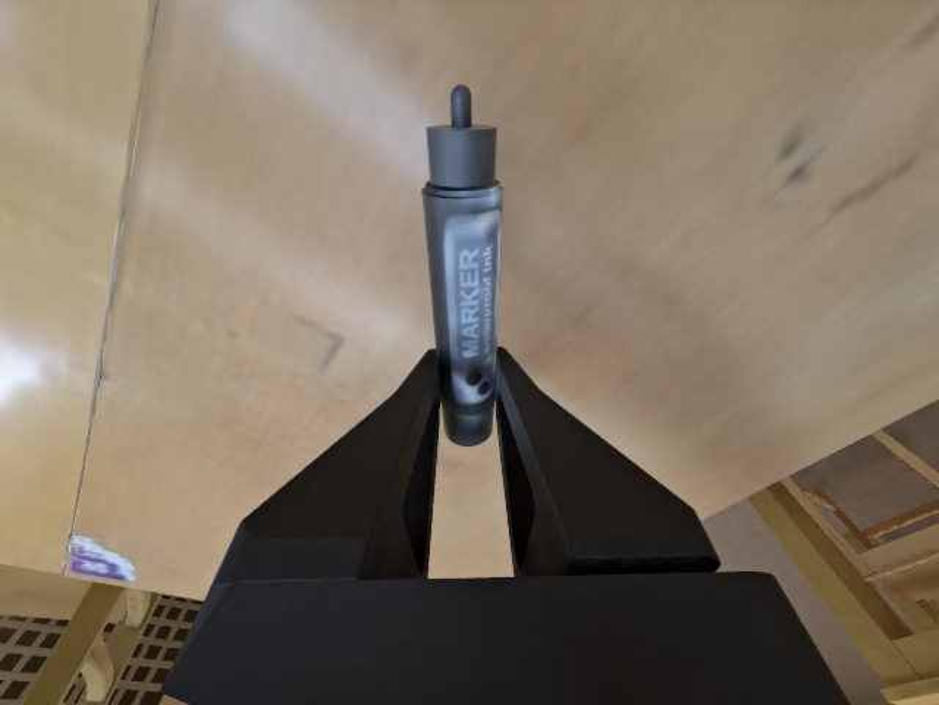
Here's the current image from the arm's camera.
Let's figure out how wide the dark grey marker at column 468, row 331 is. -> 1.8 centimetres
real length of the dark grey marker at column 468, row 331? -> 10.1 centimetres
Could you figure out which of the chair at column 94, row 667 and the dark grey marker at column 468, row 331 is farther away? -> the chair
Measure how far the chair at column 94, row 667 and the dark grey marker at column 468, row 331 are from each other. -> 95.3 centimetres
